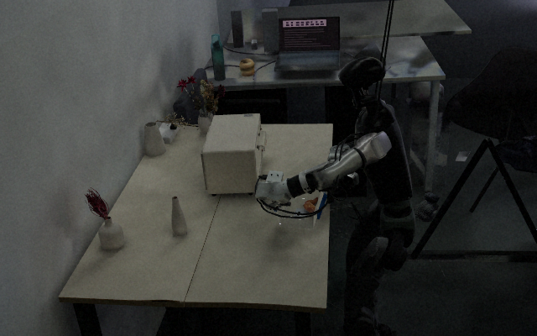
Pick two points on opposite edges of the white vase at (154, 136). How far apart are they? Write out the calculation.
Actual size ≈ 13.7 cm
Edges: (154, 122), (154, 156)
Size in the image = 156 - 122 = 34 px
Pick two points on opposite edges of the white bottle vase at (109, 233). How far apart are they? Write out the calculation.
Actual size ≈ 7.4 cm
Edges: (98, 236), (122, 230)
Size in the image = √((122 - 98)² + (236 - 230)²) = 25 px
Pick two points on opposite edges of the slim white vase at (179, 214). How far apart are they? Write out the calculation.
Actual size ≈ 11.3 cm
Edges: (179, 202), (179, 236)
Size in the image = 236 - 202 = 34 px
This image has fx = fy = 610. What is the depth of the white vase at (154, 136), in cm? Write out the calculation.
Distance from the camera = focal length · actual size / size in the image = 610 · 13.7 / 34 = 245.8 cm
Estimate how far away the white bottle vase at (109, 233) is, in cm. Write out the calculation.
Distance from the camera = focal length · actual size / size in the image = 610 · 7.4 / 25 = 180.6 cm
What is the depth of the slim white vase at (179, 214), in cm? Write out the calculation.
Distance from the camera = focal length · actual size / size in the image = 610 · 11.3 / 34 = 202.7 cm
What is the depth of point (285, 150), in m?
2.449
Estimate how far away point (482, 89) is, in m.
3.288
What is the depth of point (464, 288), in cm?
283.3
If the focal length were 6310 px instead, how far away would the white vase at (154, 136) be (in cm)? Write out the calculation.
Distance from the camera = focal length · actual size / size in the image = 6310 · 13.7 / 34 = 2542.6 cm
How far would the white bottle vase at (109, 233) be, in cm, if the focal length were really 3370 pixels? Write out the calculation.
Distance from the camera = focal length · actual size / size in the image = 3370 · 7.4 / 25 = 997.5 cm
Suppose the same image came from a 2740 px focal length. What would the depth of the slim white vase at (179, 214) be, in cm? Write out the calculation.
Distance from the camera = focal length · actual size / size in the image = 2740 · 11.3 / 34 = 910.6 cm
